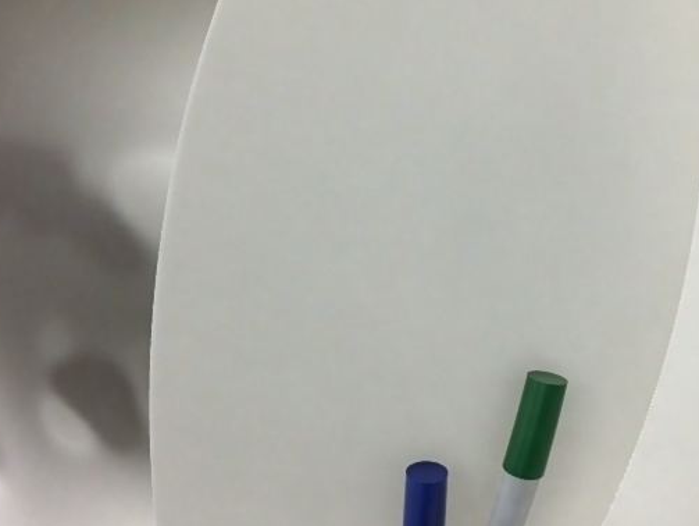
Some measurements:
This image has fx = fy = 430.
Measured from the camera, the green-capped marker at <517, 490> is 14.9 centimeters away.
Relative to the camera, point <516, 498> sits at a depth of 14.9 centimeters.
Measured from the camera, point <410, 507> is 15.1 centimeters away.
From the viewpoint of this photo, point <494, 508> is 15.7 centimeters away.
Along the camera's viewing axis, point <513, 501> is 15.0 centimeters out.
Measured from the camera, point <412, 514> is 15.0 centimeters away.
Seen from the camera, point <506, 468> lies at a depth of 15.4 centimeters.
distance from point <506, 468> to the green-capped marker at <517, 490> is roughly 1.1 centimeters
